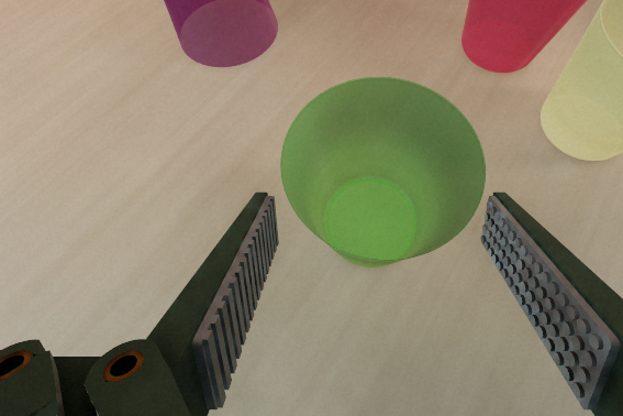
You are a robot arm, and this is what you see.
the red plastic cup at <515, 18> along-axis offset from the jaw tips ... 9.1cm
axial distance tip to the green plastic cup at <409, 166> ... 4.5cm
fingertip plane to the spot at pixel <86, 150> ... 8.1cm
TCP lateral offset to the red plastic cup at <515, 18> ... Right: 8.7cm
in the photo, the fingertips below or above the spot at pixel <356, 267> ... Above
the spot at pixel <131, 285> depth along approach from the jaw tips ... 1.8cm
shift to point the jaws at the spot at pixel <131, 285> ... Left: 13.3cm, down: 6.0cm
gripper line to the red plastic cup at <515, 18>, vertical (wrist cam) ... Up: 7.7cm
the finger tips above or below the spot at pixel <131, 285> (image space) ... Above
